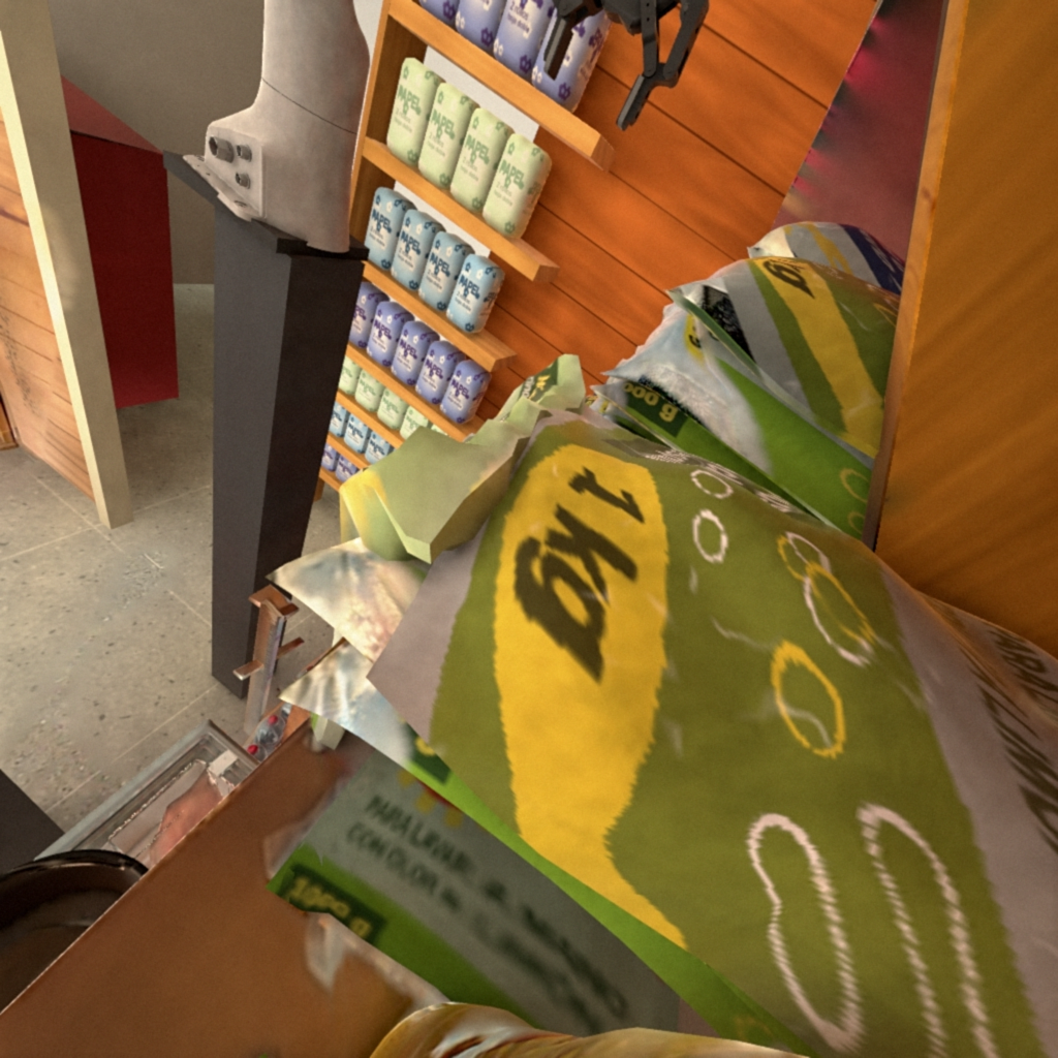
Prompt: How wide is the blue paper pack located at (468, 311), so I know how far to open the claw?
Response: 0.12 m

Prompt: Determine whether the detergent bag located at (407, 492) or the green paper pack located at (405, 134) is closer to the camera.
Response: The detergent bag

